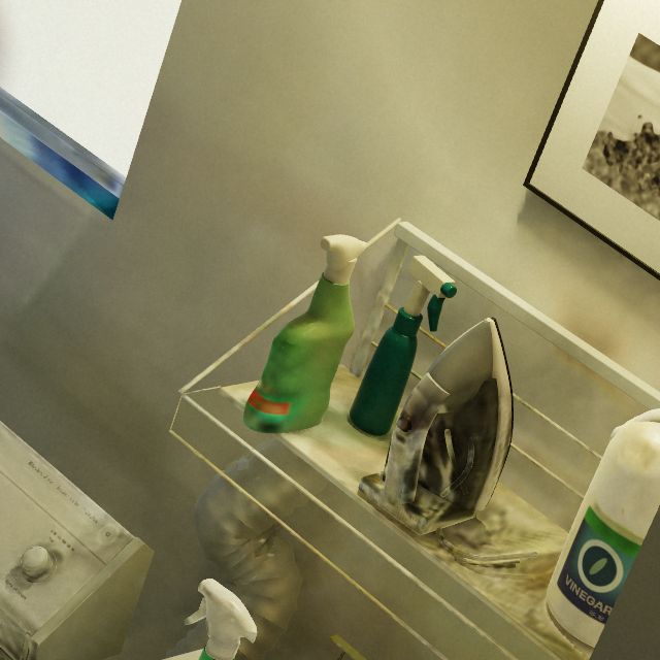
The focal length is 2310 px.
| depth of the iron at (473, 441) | 2.5 m |
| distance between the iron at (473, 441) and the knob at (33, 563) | 0.6 m |
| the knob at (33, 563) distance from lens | 2.7 m |
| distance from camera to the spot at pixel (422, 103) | 2.8 m |
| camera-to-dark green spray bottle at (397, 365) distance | 2.7 m |
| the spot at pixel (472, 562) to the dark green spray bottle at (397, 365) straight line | 0.3 m |
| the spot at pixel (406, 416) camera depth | 2.5 m |
